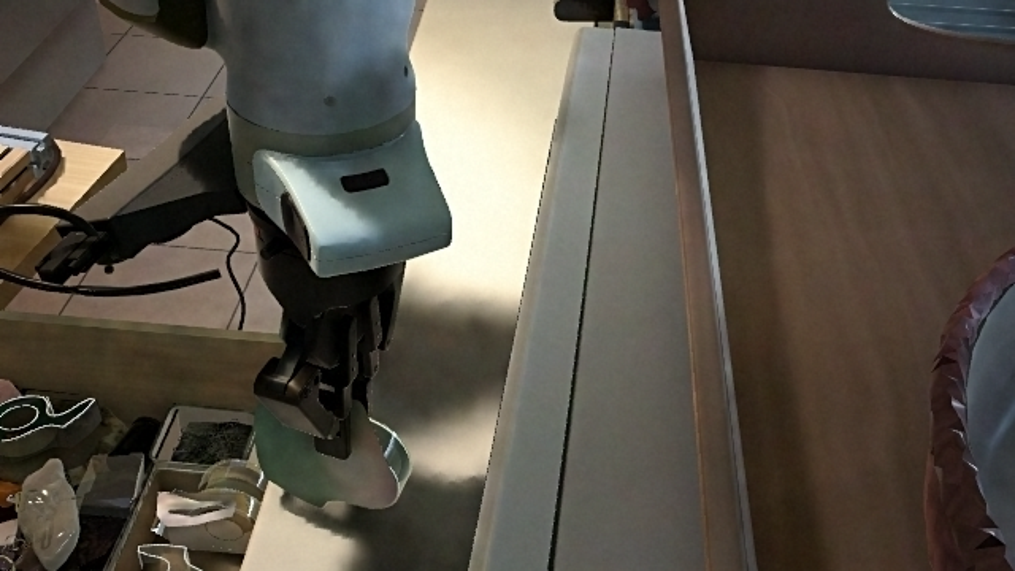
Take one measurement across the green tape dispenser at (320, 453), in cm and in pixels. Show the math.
Real span: about 9.7 cm
Edges: (256, 453), (410, 453)
Span in pixels = 410 - 256 = 154 px
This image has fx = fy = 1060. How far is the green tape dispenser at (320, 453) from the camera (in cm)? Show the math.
Depth = focal length * real span / span in pixels = 1060 * 9.7 / 154 = 66.8 cm
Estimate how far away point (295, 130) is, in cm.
46.2
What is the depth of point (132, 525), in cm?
84.2
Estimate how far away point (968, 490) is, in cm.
21.1
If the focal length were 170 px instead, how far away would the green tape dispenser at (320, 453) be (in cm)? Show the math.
Depth = focal length * real span / span in pixels = 170 * 9.7 / 154 = 10.7 cm
